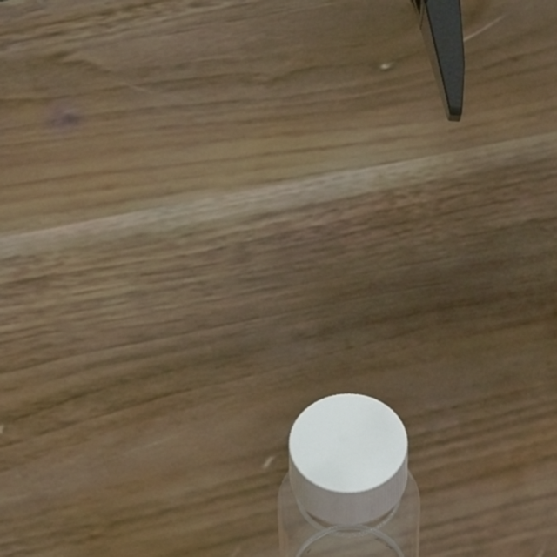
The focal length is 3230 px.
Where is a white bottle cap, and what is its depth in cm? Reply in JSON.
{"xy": [345, 467], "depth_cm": 100.0}
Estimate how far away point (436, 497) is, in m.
1.090
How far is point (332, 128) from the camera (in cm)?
118.2
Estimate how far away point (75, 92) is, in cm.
119.0
